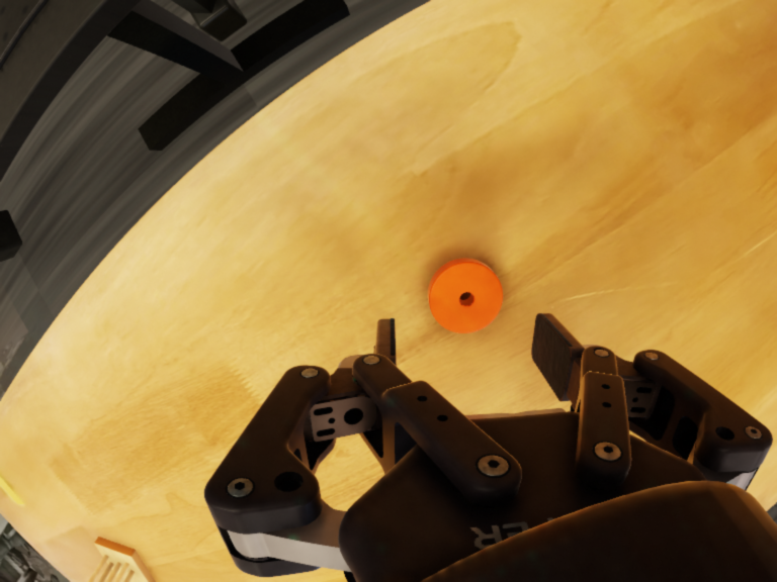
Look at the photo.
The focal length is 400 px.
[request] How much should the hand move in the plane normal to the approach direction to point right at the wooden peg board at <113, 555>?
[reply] Left 31.5 centimetres / down 27.4 centimetres.
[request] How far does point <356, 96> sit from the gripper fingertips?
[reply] 11.8 centimetres.
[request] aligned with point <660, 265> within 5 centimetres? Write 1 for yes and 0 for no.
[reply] 0
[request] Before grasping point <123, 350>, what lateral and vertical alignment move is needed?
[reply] Left 20.1 centimetres / down 3.2 centimetres.
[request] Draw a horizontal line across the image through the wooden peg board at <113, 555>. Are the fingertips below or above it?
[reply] Above.
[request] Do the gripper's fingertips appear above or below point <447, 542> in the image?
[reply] Above.
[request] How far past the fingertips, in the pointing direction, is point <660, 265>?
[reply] 3.0 centimetres.
